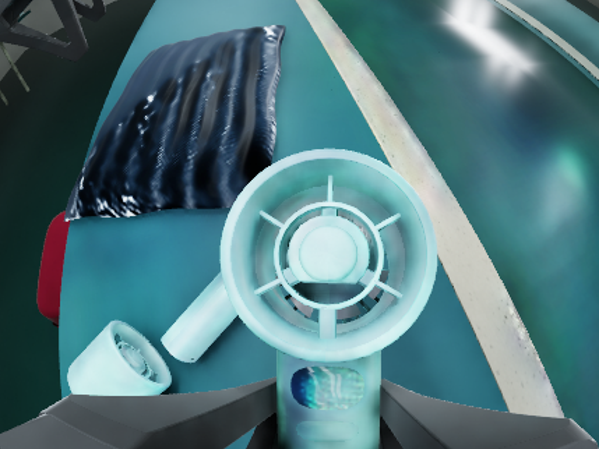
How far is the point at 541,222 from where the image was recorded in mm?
208

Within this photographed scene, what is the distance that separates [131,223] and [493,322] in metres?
0.303

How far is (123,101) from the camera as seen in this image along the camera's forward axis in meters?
0.343

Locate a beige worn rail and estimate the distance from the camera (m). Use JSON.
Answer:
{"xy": [510, 353], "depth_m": 0.166}

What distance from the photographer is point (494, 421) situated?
3.5 cm

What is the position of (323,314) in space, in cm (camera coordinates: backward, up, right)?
(-7.9, -2.3, 0.6)

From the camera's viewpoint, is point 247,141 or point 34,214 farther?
point 34,214

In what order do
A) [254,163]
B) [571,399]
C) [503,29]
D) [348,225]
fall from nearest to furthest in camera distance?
[348,225]
[571,399]
[254,163]
[503,29]

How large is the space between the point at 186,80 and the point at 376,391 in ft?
1.223

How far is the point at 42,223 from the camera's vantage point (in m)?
1.263

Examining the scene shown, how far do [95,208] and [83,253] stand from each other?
1.76 inches

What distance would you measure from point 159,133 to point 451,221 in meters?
0.286

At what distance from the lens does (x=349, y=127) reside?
0.287 metres

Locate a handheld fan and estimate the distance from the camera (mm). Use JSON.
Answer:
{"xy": [313, 209], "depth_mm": 87}

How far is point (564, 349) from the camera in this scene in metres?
0.157

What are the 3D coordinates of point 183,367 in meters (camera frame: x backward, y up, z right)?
(-0.199, -0.101, -0.083)

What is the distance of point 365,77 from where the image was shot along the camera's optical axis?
1.055 ft

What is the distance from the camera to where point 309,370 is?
8.0cm

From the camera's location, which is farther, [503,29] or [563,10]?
[563,10]
